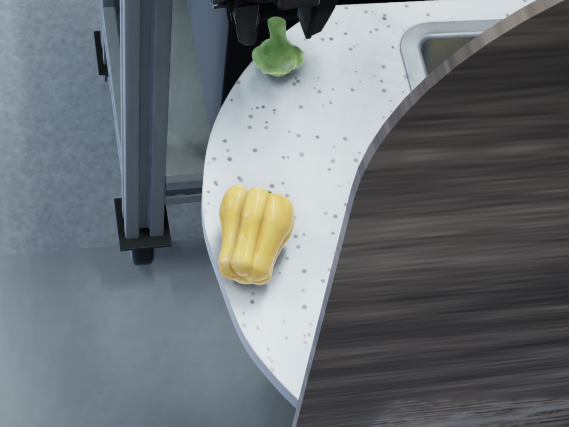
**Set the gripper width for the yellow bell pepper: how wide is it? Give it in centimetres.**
4.5

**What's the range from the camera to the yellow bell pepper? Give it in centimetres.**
79.7

